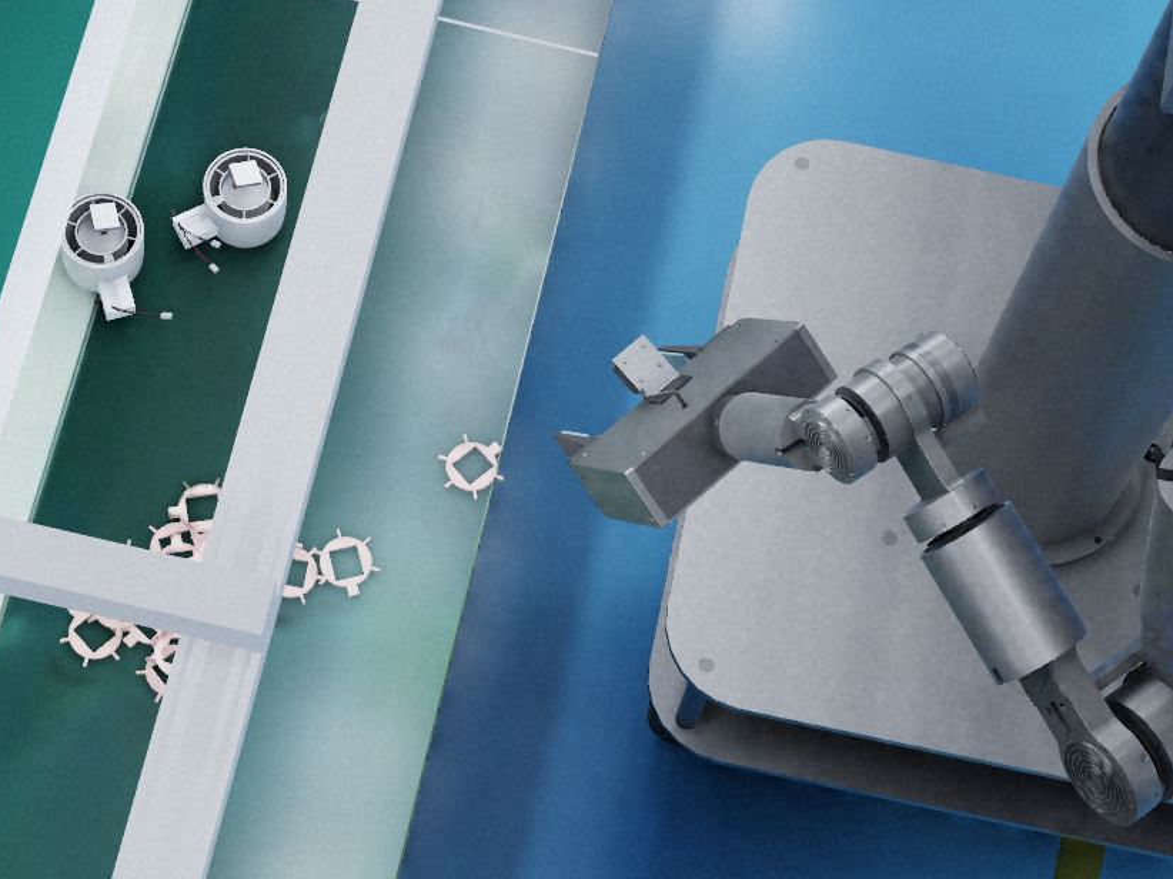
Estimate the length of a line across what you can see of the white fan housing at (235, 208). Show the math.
Actual size ≈ 6.9 cm
Edges: (204, 181), (271, 239)
Apparent size = √((271 - 204)² + (239 - 181)²) = 89 px
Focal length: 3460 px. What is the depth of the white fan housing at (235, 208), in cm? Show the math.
Distance from the camera = focal length · actual size / apparent size = 3460 · 6.9 / 89 = 268.2 cm
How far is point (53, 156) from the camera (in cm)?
213.0
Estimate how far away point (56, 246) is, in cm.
210.5
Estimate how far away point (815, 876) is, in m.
3.235
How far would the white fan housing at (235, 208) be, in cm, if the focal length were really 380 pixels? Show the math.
Distance from the camera = focal length · actual size / apparent size = 380 · 6.9 / 89 = 29.5 cm
